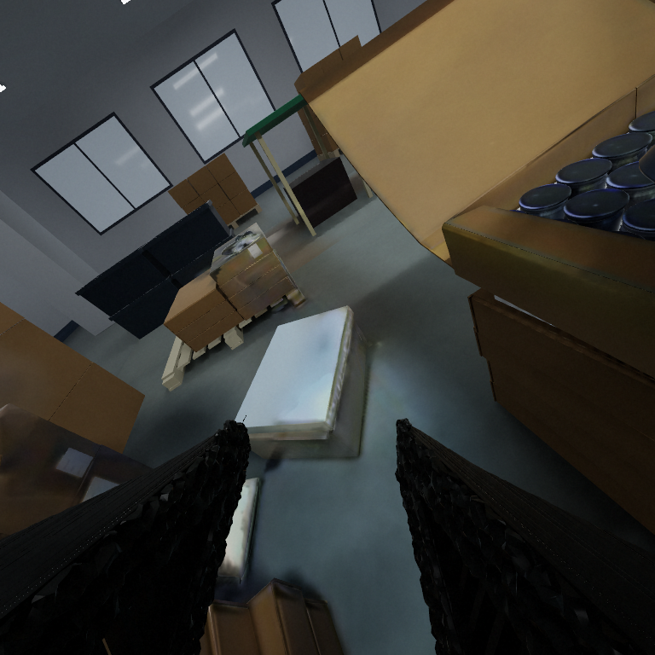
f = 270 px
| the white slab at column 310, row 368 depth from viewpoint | 705 mm. |
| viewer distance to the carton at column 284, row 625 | 358 mm. |
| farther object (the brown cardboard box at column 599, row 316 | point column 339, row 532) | Point column 339, row 532. |
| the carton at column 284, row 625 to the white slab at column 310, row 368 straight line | 454 mm. |
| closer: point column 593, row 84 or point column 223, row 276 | Point column 593, row 84. |
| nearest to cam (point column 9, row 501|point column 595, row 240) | Point column 595, row 240. |
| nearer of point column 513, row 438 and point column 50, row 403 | Point column 513, row 438. |
